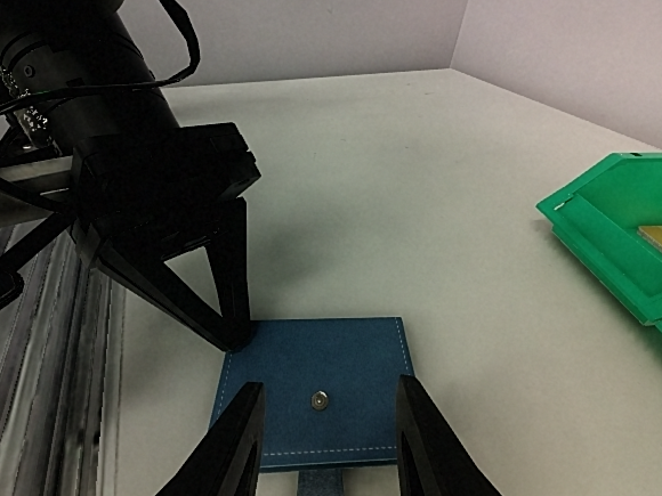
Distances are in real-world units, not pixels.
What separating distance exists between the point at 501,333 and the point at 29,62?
287 mm

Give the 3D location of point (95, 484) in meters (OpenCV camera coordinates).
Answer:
(-0.117, 0.117, 0.151)

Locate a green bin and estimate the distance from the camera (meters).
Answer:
(655, 286), 0.185 meters

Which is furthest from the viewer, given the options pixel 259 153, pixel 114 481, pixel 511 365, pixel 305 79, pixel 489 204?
pixel 305 79

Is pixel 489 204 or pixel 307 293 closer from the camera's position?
pixel 307 293

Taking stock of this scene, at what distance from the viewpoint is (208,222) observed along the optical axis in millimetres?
152

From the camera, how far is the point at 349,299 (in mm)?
217

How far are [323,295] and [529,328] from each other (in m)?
0.146

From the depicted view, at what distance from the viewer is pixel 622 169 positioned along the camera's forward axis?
0.232m

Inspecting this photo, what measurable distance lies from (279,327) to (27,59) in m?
0.166

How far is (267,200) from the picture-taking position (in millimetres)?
301

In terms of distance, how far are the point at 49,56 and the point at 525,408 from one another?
0.942 ft

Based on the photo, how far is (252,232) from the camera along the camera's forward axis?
266 millimetres

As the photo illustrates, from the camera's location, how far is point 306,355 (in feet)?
0.547

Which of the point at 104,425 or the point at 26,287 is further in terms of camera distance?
the point at 26,287

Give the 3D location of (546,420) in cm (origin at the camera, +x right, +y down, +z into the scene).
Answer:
(12.0, 9.6, 16.3)

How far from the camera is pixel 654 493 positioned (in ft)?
0.463

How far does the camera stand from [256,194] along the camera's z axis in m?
0.307
